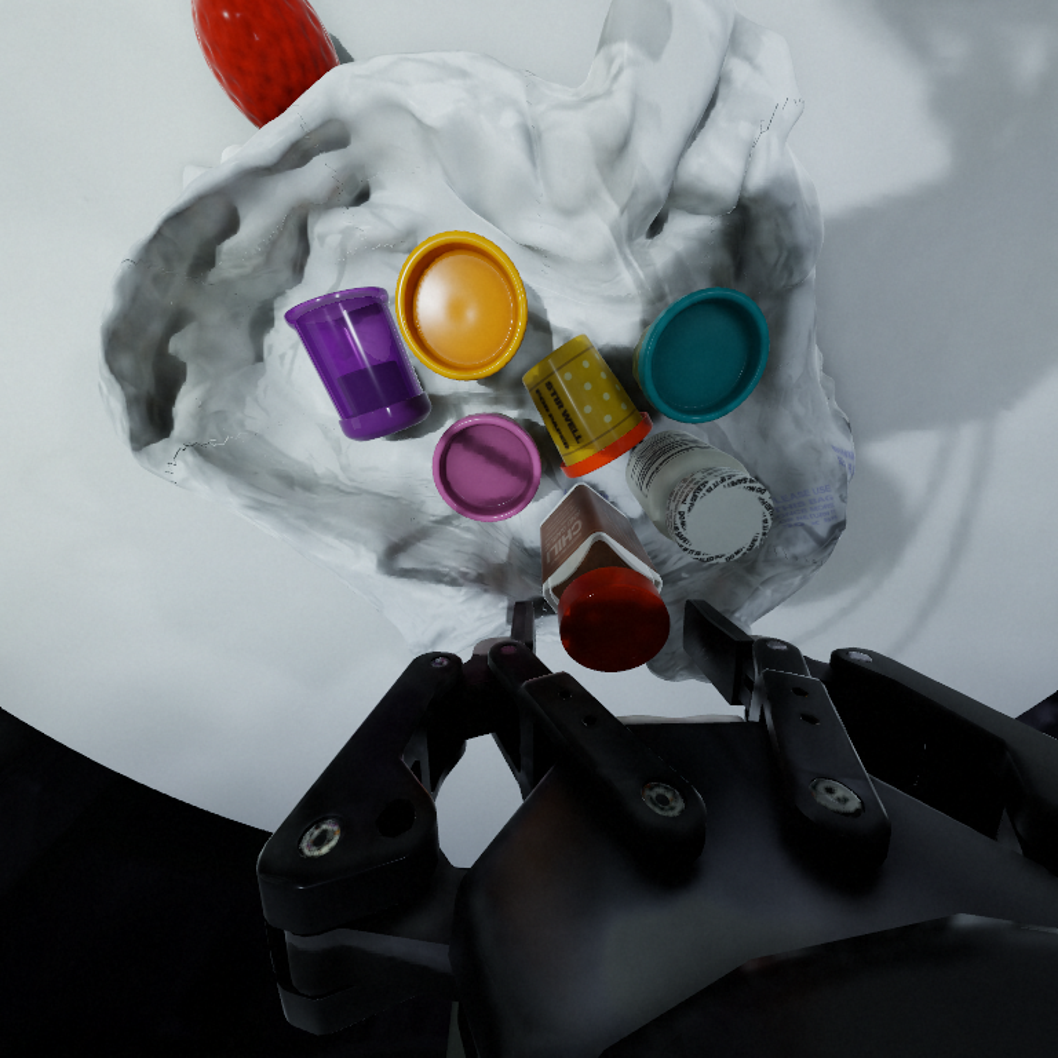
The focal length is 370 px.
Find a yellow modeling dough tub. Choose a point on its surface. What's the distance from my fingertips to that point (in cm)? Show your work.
Where the fingertips would meet: at (606, 618), depth ~ 15.6 cm
Yellow modeling dough tub: at (587, 397), depth ~ 17.0 cm
Forward = object depth - fingertip depth = 17.0 - 15.6 = 1.4 cm
Right of the fingertips ~ -0.5 cm
Down from the fingertips ~ -9.7 cm
Straight-line distance = sqrt(forward**2 + right**2 + down**2) = sqrt(1.4**2 + (-0.5)**2 + (-9.7)**2) = 9.8 cm
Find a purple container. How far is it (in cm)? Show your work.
Pixel: (334, 332)
Edges: (312, 365), (400, 334)
Size in the image = sqrt((400 - 312)**2 + (365 - 334)**2) = 93 px
Actual size ~ 4.1 cm
Depth = focal length * actual size / size in the image = 370 * 4.1 / 93 = 16.3 cm
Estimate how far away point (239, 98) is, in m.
0.14
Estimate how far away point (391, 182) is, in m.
0.15
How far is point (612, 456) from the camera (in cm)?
17.3
